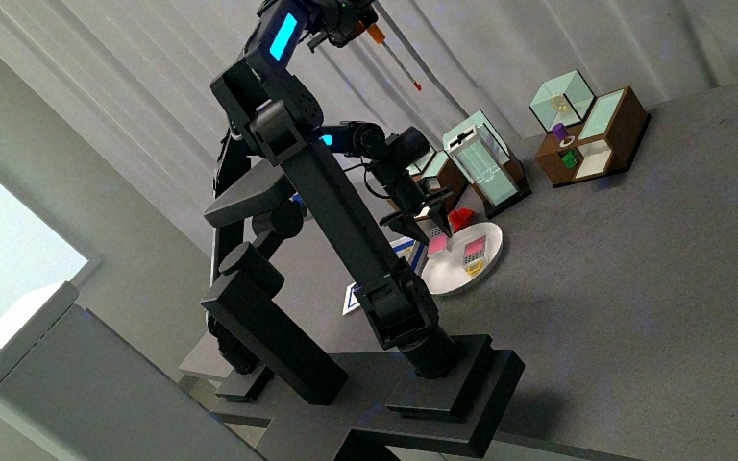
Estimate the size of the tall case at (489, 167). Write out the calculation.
Real size ≈ 20.6 cm
Opposite edges: (460, 123), (514, 205)
Size in pixels = √((514 − 460)² + (205 − 123)²) = 98 px
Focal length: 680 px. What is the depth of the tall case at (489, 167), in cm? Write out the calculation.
Depth = focal length × real size / size in pixels = 680 × 20.6 / 98 = 142.9 cm
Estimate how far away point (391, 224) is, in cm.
131.8
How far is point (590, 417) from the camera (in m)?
0.855
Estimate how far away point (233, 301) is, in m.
0.961
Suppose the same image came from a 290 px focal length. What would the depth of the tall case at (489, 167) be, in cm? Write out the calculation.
Depth = focal length × real size / size in pixels = 290 × 20.6 / 98 = 61.0 cm
